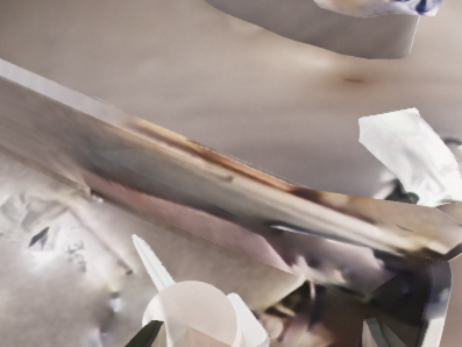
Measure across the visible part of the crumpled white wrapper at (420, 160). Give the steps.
Actual size ≈ 4.1 cm
Edge pixels: (398, 179), (443, 142)
Apparent size = √((443 - 398)² + (179 - 142)²) = 58 px
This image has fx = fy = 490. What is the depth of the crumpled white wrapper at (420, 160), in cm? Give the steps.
Distance from the camera = focal length × actual size / apparent size = 490 × 4.1 / 58 = 34.6 cm
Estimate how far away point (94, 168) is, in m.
0.299
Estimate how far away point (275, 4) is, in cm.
40.0
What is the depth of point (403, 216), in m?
0.253
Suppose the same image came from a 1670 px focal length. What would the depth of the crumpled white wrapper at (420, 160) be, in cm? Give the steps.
Distance from the camera = focal length × actual size / apparent size = 1670 × 4.1 / 58 = 118.1 cm
